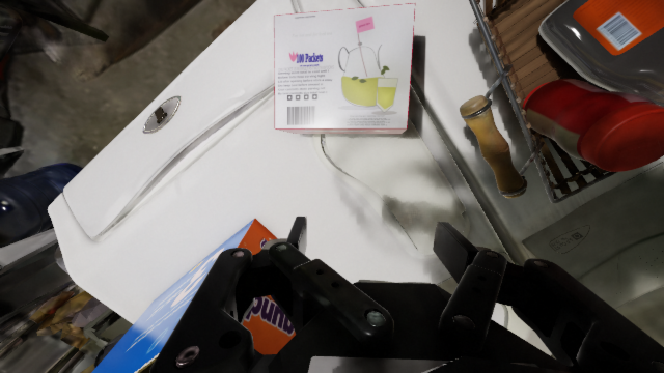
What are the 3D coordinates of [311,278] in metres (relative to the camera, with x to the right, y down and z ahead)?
(-0.007, 0.033, 0.086)

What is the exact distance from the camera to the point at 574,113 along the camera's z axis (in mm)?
247

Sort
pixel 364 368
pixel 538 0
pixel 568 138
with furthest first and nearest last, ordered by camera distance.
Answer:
pixel 538 0, pixel 568 138, pixel 364 368

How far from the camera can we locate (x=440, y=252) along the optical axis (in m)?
0.15

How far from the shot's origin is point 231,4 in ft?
3.47

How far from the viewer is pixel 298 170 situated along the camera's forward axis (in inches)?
14.51

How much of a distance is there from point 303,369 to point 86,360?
197.0 centimetres

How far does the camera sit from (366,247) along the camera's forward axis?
417 mm

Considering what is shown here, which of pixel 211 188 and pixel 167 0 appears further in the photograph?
pixel 167 0

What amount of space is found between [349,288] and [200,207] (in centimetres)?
38.1

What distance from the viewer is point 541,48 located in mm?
306

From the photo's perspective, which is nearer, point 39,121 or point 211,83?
point 211,83

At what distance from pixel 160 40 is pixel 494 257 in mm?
1495

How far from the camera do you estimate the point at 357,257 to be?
1.392 ft

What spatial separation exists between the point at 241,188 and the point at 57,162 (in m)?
1.66

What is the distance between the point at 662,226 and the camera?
1.090ft

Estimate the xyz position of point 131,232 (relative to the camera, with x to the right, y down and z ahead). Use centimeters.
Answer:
(-34.3, 7.9, 41.3)
